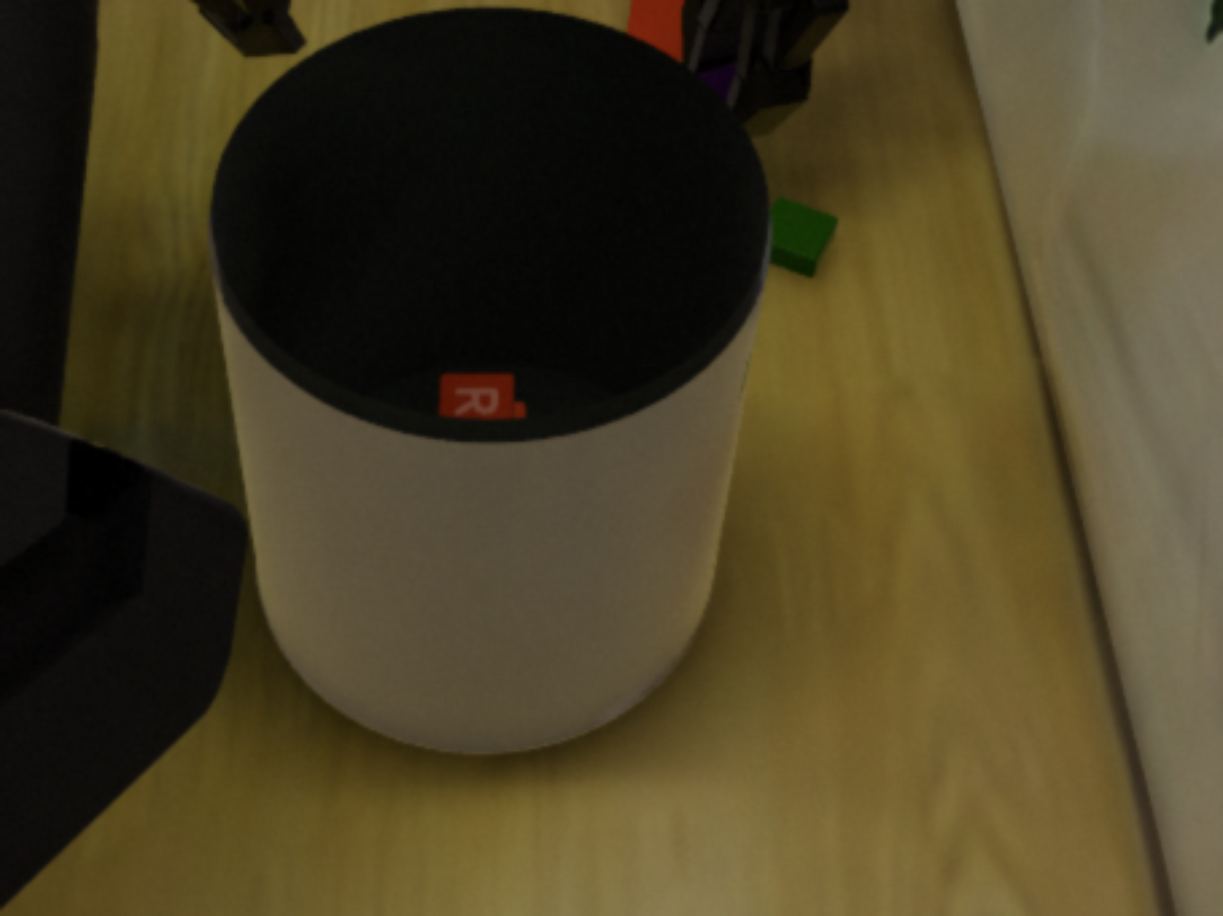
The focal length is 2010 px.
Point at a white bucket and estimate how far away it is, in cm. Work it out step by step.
Position in the image: (327, 259)
Endpoints: (488, 8), (488, 754)
Apparent span = 754 - 8 = 746 px
True span ≈ 27.8 cm
Distance from the camera = focal length * true span / apparent span = 2010 * 27.8 / 746 = 74.9 cm
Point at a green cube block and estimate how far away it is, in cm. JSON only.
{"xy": [801, 238], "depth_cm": 93.1}
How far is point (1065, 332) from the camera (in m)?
0.810
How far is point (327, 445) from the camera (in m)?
0.632
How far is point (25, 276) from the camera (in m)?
0.433
